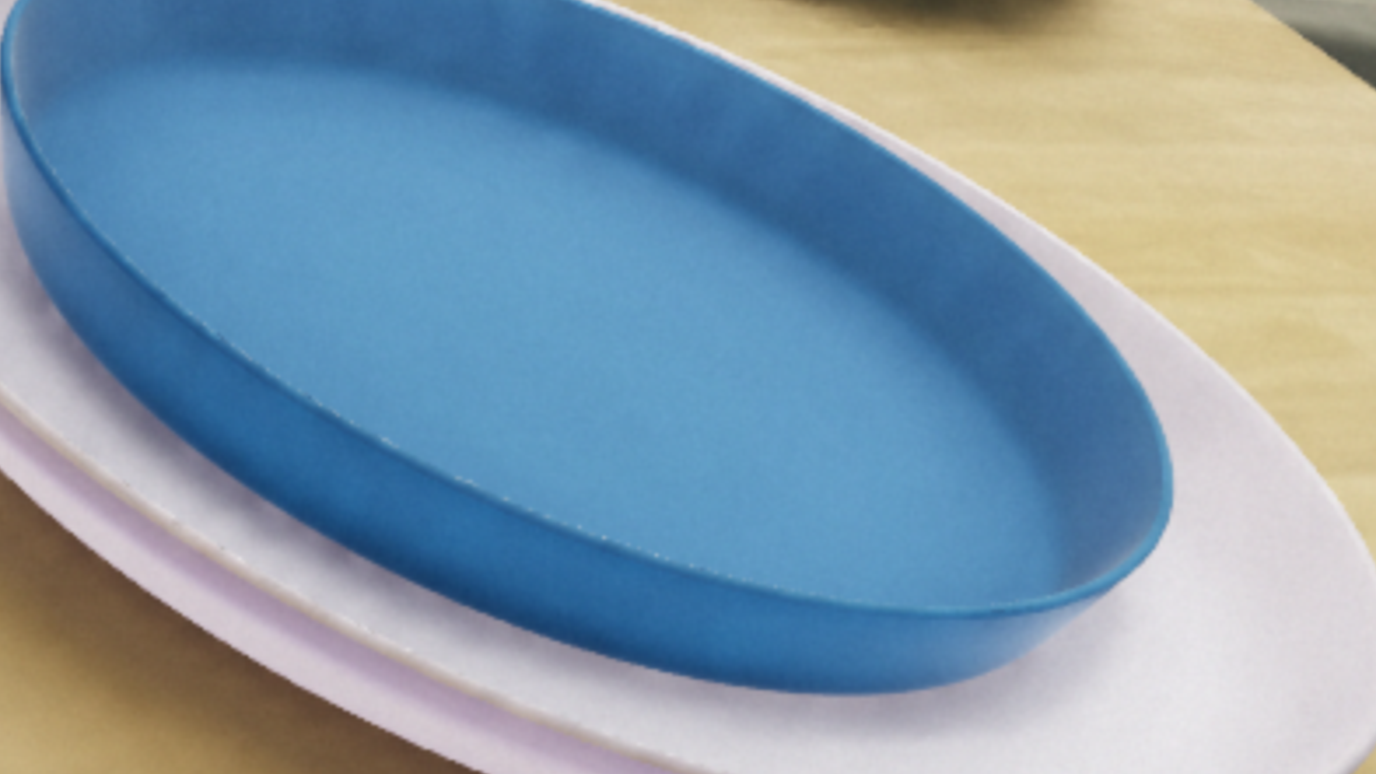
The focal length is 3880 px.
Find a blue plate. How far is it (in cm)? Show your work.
Pixel: (526, 379)
Edge pixels: (0, 36), (1109, 591)
Size in pixels = sqrt((1109 - 0)^2 + (591 - 36)^2) = 1240 px
Physical size: about 18.3 cm
Distance = focal length * physical size / size in pixels = 3880 * 18.3 / 1240 = 57.3 cm
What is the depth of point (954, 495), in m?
0.59
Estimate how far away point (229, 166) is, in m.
0.60
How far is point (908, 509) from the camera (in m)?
0.58
